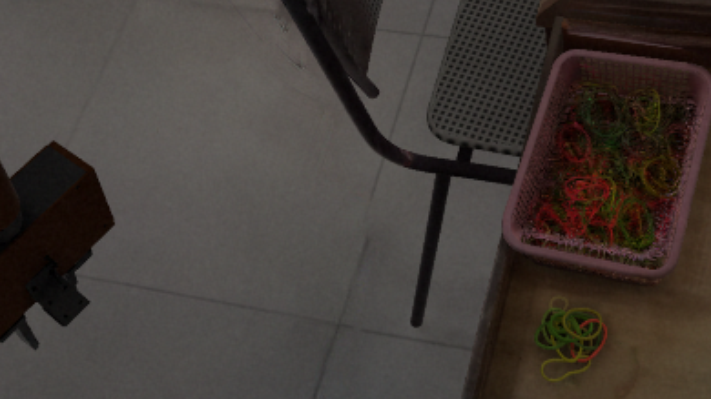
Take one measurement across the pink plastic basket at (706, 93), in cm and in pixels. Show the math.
True span ≈ 15.9 cm
Edges: (527, 143), (696, 183)
Span in pixels = sqrt((696 - 527)^2 + (183 - 143)^2) = 174 px
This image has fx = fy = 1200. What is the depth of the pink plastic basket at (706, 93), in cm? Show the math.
Distance = focal length * true span / span in pixels = 1200 * 15.9 / 174 = 109.7 cm
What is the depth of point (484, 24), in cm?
156.9
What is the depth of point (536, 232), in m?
1.108
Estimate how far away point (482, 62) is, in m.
1.538
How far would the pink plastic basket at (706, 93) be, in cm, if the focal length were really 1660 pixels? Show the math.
Distance = focal length * true span / span in pixels = 1660 * 15.9 / 174 = 151.7 cm
